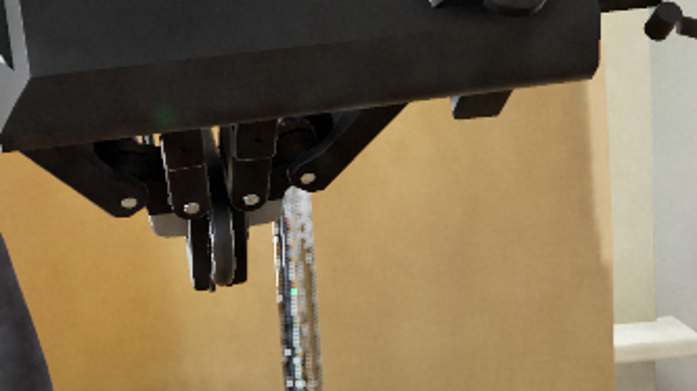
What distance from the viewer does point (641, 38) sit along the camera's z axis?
167.2 cm

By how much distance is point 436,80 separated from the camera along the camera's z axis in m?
0.343

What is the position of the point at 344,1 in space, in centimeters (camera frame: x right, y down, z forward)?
(-0.1, -4.2, 33.8)

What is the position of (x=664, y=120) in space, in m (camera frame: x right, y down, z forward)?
(0.349, -0.084, 1.704)

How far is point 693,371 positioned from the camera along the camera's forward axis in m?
1.750

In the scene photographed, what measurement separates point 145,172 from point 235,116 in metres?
0.147

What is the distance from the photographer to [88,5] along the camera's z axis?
1.081 feet

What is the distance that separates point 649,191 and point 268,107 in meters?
1.405

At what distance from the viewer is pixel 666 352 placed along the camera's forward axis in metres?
1.641

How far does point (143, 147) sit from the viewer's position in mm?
487

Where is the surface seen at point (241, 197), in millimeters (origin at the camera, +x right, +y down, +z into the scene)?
(-33, 1, 484)

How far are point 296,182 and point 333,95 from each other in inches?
5.82

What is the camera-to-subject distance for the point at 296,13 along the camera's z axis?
0.335 meters

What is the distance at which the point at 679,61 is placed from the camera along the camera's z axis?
1.696 metres

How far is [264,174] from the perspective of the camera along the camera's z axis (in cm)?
47.9
